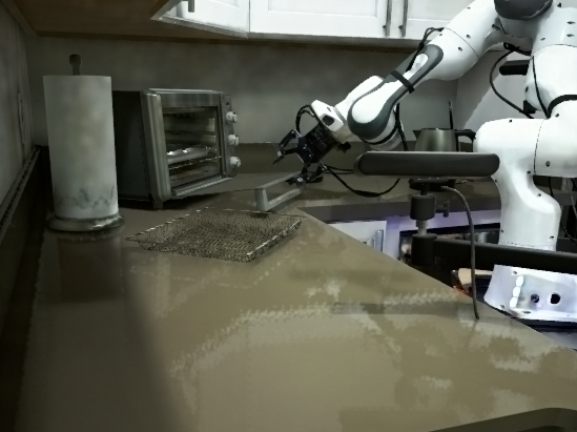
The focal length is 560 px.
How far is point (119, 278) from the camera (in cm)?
86.4
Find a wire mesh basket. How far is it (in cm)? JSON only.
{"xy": [281, 235], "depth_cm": 105.0}
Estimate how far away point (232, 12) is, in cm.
149.5
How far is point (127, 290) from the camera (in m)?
0.810
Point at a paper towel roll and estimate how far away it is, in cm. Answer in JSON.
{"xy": [81, 106], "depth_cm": 108.5}
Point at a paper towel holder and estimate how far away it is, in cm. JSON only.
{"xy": [69, 226], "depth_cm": 113.6}
